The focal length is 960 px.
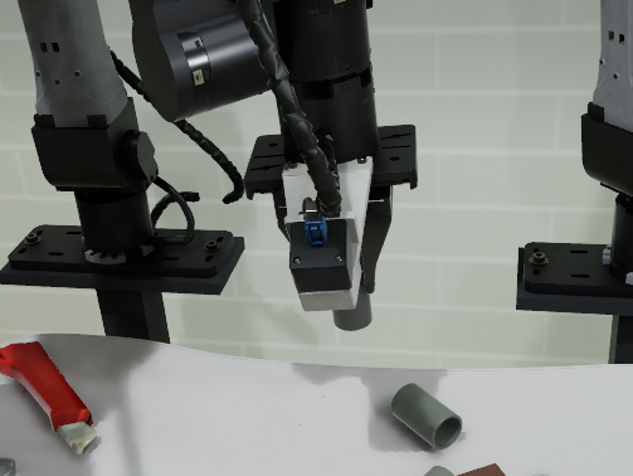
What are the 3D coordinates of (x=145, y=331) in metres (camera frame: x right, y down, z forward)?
(-0.160, 0.088, 0.894)

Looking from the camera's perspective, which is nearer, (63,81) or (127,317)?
(63,81)

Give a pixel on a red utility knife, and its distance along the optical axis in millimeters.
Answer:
(29, 364), 713 millimeters

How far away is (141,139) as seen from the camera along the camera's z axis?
2.615ft

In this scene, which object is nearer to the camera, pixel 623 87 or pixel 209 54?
pixel 209 54

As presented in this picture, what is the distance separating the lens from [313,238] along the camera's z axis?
487 mm

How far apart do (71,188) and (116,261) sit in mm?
75

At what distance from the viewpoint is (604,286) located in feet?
2.501

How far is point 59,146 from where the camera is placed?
779 mm

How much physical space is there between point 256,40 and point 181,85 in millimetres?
96

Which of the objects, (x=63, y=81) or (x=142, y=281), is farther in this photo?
(x=142, y=281)

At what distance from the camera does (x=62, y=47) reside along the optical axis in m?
0.733

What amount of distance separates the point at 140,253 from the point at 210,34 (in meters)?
0.403

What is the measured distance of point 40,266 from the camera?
0.865 metres

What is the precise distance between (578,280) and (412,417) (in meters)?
0.225

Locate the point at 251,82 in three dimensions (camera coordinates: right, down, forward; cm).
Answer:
(-3.4, -8.1, 50.0)

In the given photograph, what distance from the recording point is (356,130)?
0.544 meters

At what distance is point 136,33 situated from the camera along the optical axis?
501 millimetres

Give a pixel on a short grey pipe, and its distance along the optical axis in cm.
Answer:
(431, 414), 61.6 cm
